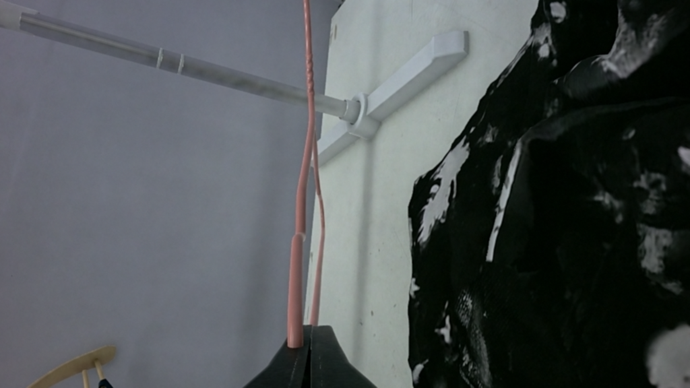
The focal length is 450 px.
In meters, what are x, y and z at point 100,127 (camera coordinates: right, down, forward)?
(-0.362, -0.098, 0.668)

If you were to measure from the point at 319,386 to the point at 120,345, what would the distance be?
626mm

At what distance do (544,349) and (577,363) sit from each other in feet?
0.069

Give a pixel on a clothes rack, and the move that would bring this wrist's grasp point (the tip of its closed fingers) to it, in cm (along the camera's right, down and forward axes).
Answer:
(83, 35), offset (-25.3, -20.0, 32.1)

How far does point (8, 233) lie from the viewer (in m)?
0.590

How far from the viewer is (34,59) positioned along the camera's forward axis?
64.5 cm

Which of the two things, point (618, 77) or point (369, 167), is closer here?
point (618, 77)

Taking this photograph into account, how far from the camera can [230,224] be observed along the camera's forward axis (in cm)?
71.4

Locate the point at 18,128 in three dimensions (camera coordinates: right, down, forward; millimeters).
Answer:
(-449, -89, 622)

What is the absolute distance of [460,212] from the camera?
1.162 feet

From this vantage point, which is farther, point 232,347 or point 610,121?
point 232,347

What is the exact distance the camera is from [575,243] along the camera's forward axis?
25.1cm

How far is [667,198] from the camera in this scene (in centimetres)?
20.8

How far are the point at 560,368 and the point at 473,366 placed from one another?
0.251 feet

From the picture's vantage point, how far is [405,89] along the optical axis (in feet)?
1.678

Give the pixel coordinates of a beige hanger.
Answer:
[99,355]

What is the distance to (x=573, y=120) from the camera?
0.255 meters

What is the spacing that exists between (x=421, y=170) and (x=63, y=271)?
49.3cm

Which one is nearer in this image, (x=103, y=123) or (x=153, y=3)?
(x=103, y=123)

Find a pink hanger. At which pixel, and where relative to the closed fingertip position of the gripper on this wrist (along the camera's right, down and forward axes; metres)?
[294,292], offset (-0.003, -0.011, -0.006)
